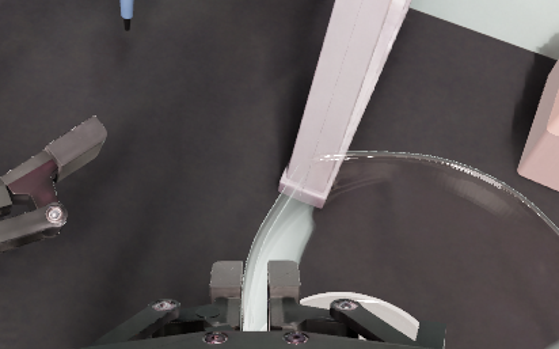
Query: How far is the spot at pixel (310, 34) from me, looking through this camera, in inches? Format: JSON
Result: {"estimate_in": 16.7}
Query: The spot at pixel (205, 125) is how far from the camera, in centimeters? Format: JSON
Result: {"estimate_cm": 38.1}
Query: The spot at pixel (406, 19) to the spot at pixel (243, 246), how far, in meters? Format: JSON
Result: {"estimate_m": 0.190}
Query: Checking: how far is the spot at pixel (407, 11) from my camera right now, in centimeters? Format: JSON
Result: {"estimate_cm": 44.4}
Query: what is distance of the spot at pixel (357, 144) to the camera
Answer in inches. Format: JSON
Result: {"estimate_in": 15.2}
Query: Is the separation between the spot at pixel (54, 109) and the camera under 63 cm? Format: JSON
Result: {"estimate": true}
